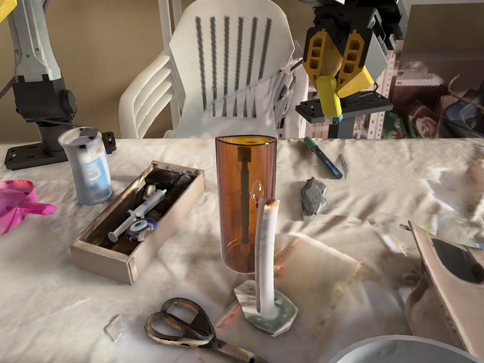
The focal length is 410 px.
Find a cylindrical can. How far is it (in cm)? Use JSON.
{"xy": [88, 158], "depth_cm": 60.7}
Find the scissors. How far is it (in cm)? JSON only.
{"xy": [193, 338], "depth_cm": 43.2}
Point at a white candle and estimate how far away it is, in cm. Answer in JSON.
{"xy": [260, 300], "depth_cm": 44.6}
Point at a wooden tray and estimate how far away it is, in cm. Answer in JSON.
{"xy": [105, 260], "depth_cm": 50.0}
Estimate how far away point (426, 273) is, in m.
0.497
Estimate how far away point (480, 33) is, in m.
1.976
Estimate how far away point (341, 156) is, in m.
0.755
